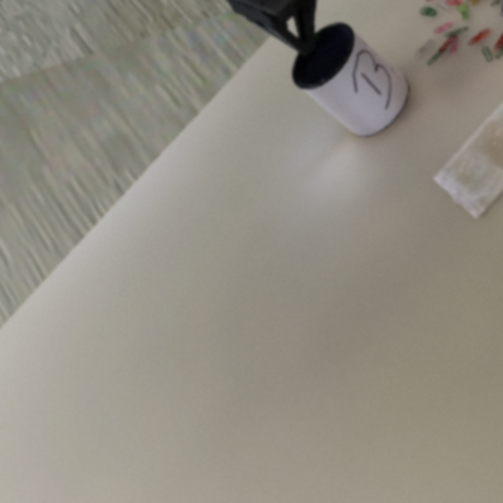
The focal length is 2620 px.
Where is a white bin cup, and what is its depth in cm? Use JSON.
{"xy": [350, 82], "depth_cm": 277.9}
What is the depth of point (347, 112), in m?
2.806
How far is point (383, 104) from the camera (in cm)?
280.7
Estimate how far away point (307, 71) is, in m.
2.839
